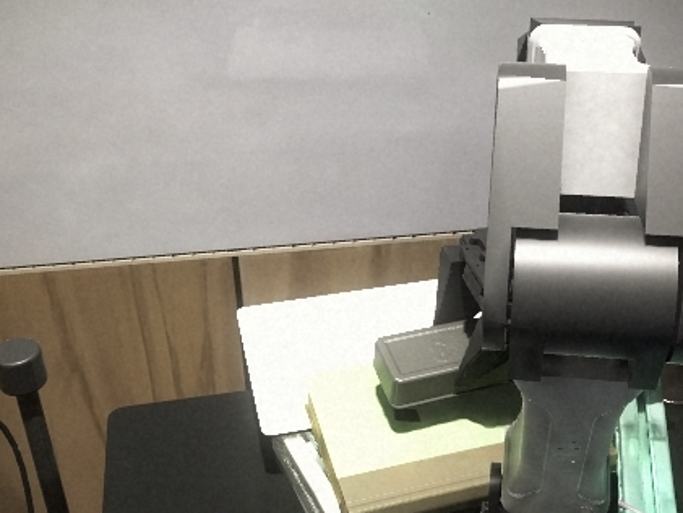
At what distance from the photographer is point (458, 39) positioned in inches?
46.65

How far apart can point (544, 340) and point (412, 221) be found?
0.890 meters

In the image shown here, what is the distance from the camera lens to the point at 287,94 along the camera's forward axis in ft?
3.933

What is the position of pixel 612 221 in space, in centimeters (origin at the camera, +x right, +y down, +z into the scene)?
(11.4, -1.5, 42.4)

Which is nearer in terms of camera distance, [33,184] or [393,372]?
[393,372]

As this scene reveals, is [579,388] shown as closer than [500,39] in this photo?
Yes

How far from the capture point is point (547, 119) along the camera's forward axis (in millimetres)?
419

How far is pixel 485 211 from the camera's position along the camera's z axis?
1.313 meters

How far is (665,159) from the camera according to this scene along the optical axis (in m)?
0.409

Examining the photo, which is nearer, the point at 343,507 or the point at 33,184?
the point at 343,507

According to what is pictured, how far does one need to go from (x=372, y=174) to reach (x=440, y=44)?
18.3 centimetres

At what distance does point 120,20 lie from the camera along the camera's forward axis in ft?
3.715

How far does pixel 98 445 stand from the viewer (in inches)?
57.06

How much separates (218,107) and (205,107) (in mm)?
15

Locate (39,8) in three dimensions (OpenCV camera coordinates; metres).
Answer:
(-0.326, -0.267, 1.117)

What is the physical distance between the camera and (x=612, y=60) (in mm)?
470
